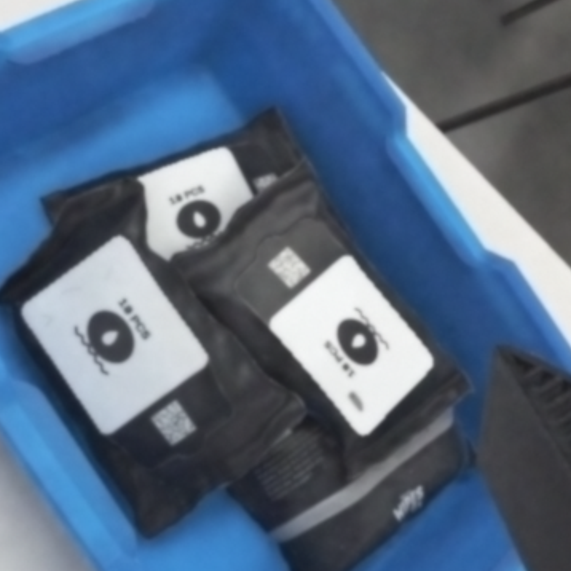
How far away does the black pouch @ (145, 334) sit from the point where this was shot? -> 348 mm
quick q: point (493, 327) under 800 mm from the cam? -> Yep
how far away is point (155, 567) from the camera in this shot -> 372 mm
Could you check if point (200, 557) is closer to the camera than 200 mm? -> Nope
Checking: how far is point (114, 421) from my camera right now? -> 352 mm
